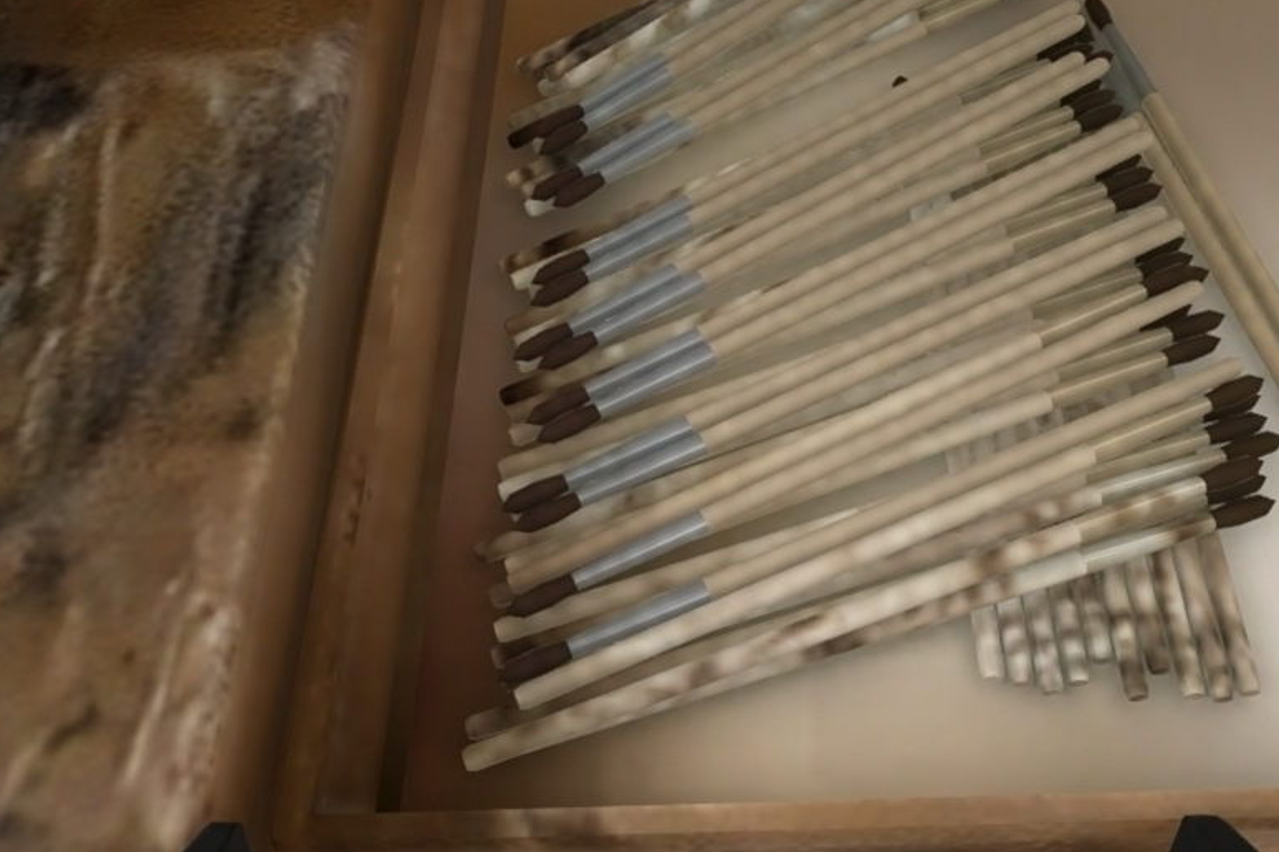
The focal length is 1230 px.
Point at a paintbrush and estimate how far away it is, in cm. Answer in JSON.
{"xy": [1097, 452], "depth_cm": 30.2}
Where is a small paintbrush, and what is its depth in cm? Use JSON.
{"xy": [752, 71], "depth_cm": 39.0}
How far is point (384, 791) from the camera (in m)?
0.275
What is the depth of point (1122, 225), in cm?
34.3
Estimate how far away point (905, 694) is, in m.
0.286
